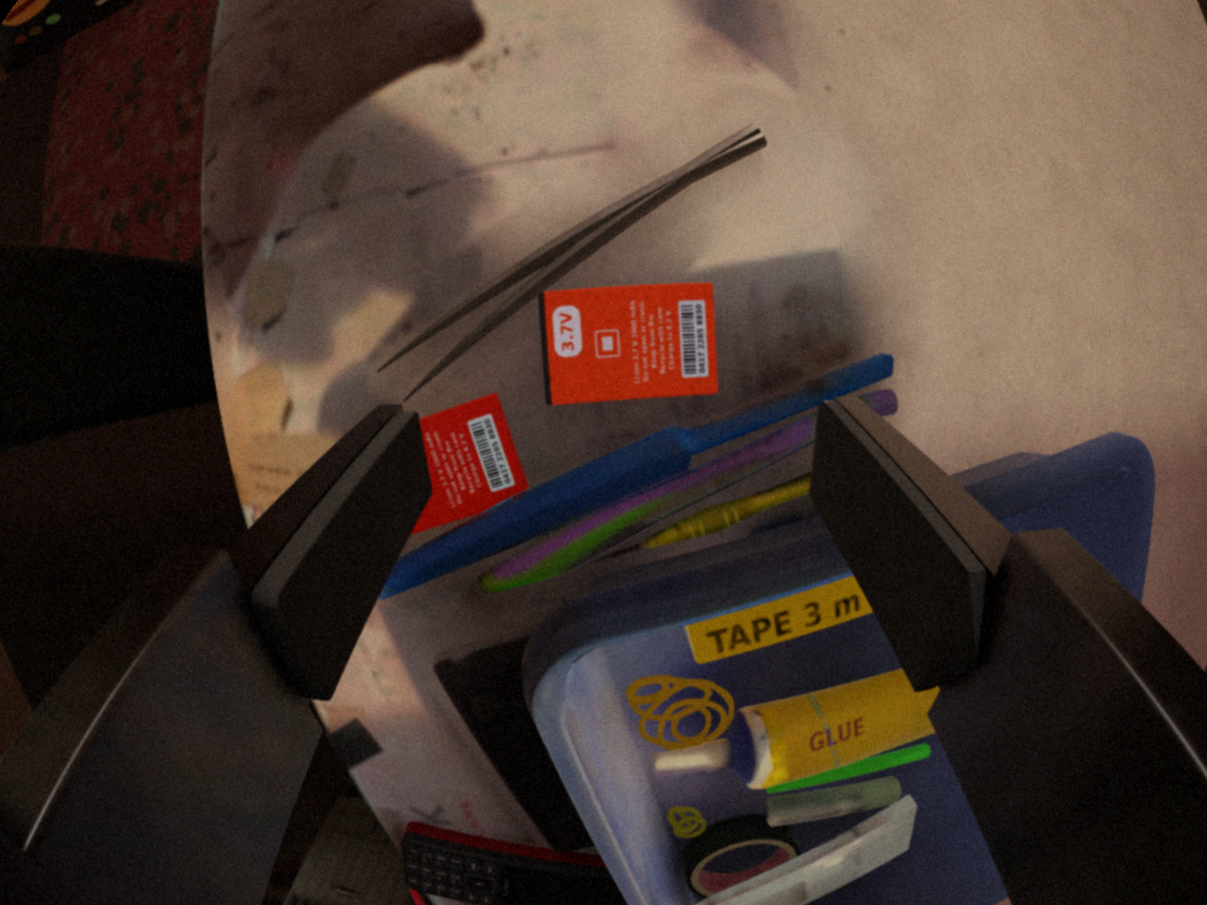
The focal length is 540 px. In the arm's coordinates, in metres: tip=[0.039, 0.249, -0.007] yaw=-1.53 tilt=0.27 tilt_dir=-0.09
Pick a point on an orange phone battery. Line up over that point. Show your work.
Orange phone battery: pixel (666, 326)
Where the gripper would land: (608, 398)
Error right in the picture ≈ 0.018 m
Error up in the picture ≈ 0.021 m
Picture right, in the arm's axes = (cos(yaw), sin(yaw)) = (cos(-1.53), sin(-1.53)) = (0.041, -0.999)
Picture up, in the arm's axes = (-sin(yaw), cos(yaw)) = (0.999, 0.041)
Move = error right · picture right + error up · picture up = 0.018 · (0.041, -0.999) + 0.021 · (0.999, 0.041) = (0.022, -0.017) m
Goal = tip + move = (0.039, 0.249) + (0.022, -0.017) = (0.061, 0.232) m
Length of the move = √(0.022² + (-0.017)²) = 0.028 m
Lined up already (within 0.02 m)? 0.028 ≥ 0.02, so no
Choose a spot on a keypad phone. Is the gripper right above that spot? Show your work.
Keypad phone: pixel (495, 866)
Where the gripper would land: (608, 398)
Error right in the picture ≈ -0.058 m
Error up in the picture ≈ -0.201 m
Picture right, in the arm's axes = (cos(yaw), sin(yaw)) = (cos(-1.53), sin(-1.53)) = (0.041, -0.999)
Picture up, in the arm's axes = (-sin(yaw), cos(yaw)) = (0.999, 0.041)
Move = error right · picture right + error up · picture up = -0.058 · (0.041, -0.999) + (-0.201) · (0.999, 0.041) = (-0.203, 0.050) m
Goal = tip + move = (0.039, 0.249) + (-0.203, 0.050) = (-0.164, 0.299) m
Length of the move = √((-0.203)² + 0.050²) = 0.209 m
Lined up (within 0.02 m)? 0.209 ≥ 0.02, so no
